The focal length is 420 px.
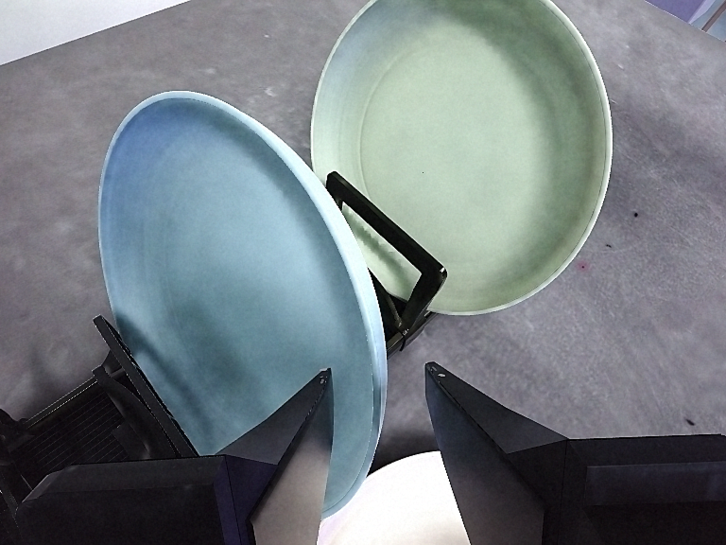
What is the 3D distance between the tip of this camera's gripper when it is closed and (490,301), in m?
0.149

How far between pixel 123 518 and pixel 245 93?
43.5 cm

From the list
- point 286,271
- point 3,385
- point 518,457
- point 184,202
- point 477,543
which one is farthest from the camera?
point 3,385

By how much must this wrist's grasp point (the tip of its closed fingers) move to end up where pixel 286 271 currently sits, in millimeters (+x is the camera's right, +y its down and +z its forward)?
(-38, -36, 47)

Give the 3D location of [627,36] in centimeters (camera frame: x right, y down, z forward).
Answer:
(33.6, -30.1, 54.4)

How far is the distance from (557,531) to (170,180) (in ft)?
0.716

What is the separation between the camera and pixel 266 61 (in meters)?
0.451

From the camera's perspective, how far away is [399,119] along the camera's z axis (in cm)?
28.0

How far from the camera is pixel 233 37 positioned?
467mm

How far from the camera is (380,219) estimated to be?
26.2cm

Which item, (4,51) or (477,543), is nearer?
(477,543)

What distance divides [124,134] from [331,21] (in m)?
0.393

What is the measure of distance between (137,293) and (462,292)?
0.680 feet

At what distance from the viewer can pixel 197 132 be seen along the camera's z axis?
0.187 metres

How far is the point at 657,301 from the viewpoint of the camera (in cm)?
34.6

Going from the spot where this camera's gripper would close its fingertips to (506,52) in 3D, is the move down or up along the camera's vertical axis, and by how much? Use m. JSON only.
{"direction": "up", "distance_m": 0.152}

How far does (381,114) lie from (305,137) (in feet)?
0.434

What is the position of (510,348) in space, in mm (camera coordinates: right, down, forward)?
(108, 56, 312)

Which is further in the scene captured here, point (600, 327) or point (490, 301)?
point (600, 327)

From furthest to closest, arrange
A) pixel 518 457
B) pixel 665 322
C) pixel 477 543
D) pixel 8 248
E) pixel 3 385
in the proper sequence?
pixel 665 322 → pixel 8 248 → pixel 3 385 → pixel 477 543 → pixel 518 457

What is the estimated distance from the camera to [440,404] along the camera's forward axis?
0.111 m

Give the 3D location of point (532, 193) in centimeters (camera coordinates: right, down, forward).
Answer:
(9.6, -4.5, 24.1)

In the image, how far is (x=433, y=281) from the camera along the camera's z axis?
10.14 inches

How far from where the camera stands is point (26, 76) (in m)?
0.405

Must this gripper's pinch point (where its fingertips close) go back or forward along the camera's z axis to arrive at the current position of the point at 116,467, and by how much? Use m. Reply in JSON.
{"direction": "back", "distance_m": 0.079}

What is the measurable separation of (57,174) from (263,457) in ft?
1.247
